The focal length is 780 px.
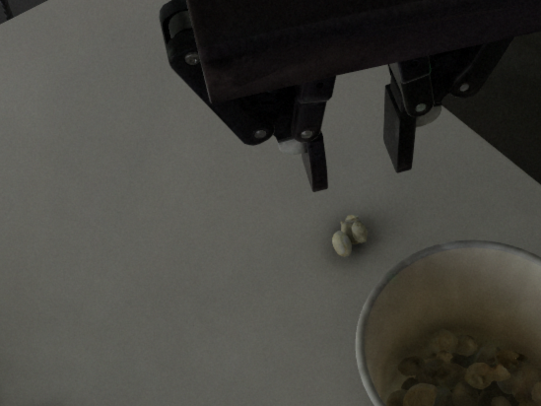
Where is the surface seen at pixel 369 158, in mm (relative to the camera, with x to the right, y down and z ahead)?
(60, -27, 475)

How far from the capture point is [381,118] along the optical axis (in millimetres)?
492

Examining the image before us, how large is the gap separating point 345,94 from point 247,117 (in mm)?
222

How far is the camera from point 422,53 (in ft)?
0.561

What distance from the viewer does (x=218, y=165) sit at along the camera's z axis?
484 mm

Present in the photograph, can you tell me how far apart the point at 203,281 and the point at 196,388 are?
63mm

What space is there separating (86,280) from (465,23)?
328mm

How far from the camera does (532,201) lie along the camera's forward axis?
0.443m

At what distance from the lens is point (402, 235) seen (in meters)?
0.440

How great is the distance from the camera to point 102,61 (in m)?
0.549

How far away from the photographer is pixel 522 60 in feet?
3.089

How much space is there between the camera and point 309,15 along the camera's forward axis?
15.2cm

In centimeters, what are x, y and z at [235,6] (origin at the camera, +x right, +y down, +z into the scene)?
(-0.7, -3.8, 15.3)

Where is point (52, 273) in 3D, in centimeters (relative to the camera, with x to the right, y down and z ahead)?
(-12.3, 4.0, 45.0)

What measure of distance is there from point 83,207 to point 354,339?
0.604ft

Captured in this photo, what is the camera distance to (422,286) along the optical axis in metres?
0.312
